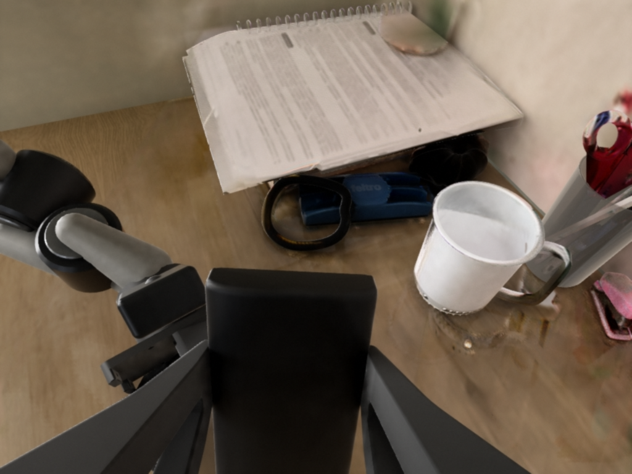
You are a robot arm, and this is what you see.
Distance of the pink mini stapler @ column 607, row 292 from the lens (cm)? Number only. 37.1
Compute the depth of the white spiral booklet @ column 269, row 124 in camera coordinates. Measure in cm. Number only. 39.0
how far the black block @ column 278, row 389 from the white mug @ column 463, row 235
Measure in cm. Number only. 32.7
Can you tell me which is farther away, the black block @ column 278, row 389 or pixel column 399, row 413? black block @ column 278, row 389
Compute the depth of pixel column 261, row 418 in camera coordinates. Measure in cm. Number only. 10.6
Is pixel column 17, row 160 more remote from the camera than the white mug @ column 463, row 235? Write 1 for yes and 0 for no. 0
Which one is farther, camera-wise: pixel column 421, row 155 or pixel column 49, row 202? pixel column 421, row 155
Does pixel column 404, row 128 fall at a range of less than 20 cm from the camera? Write 1 for yes and 0 for no. 0
